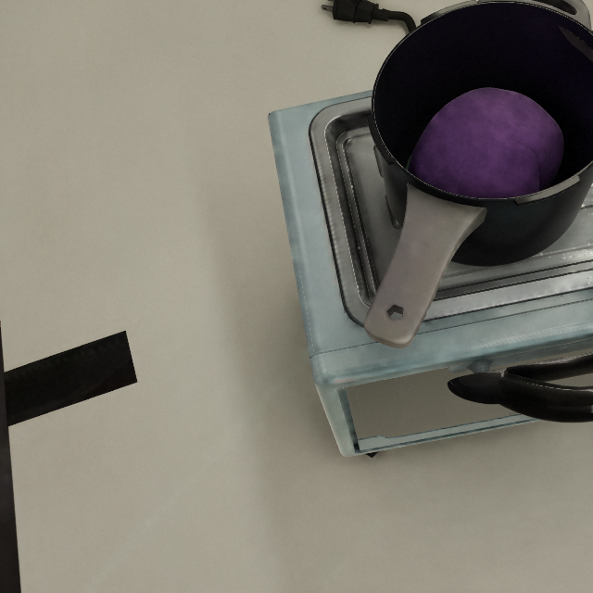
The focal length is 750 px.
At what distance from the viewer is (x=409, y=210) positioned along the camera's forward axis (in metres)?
0.342

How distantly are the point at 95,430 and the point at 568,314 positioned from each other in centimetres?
38.9

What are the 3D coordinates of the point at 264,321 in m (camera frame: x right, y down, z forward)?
(-0.027, 0.021, 0.625)

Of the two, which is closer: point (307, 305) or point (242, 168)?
point (307, 305)

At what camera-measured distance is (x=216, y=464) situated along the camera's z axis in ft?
1.901

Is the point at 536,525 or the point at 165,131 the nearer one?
the point at 536,525

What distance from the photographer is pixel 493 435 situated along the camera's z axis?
1.836 ft

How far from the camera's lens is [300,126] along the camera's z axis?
0.451 metres

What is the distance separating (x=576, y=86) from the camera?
38.5 cm

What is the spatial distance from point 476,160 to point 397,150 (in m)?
0.075

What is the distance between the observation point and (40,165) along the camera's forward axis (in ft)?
2.385

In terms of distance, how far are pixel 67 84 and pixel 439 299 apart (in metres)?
0.535

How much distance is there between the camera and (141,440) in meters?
0.596

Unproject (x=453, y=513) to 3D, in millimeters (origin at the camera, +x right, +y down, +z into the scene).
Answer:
(114, 157, 540)

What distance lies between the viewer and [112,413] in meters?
0.609

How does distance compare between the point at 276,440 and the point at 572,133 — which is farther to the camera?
the point at 276,440

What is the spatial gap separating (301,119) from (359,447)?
226 millimetres

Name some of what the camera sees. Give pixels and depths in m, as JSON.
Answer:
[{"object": "light blue toaster oven", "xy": [479, 355], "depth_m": 0.382}]
